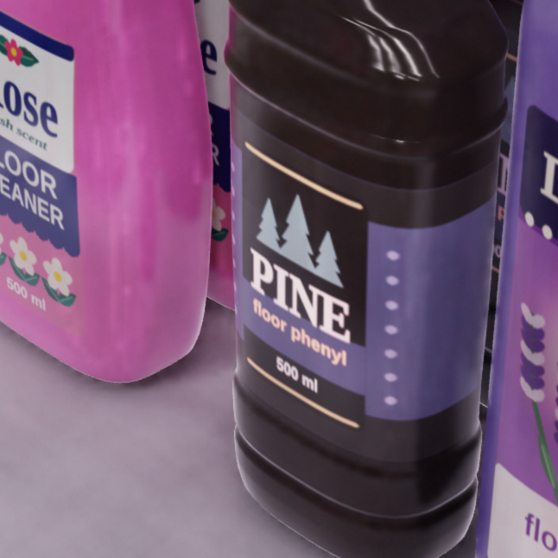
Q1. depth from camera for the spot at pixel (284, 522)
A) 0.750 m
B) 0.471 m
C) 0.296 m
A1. A

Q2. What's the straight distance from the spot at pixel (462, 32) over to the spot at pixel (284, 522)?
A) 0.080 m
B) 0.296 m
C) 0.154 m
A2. C

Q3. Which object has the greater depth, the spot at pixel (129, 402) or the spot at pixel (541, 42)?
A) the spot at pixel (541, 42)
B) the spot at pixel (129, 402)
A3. B

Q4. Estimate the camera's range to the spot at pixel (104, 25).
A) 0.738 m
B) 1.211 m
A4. A

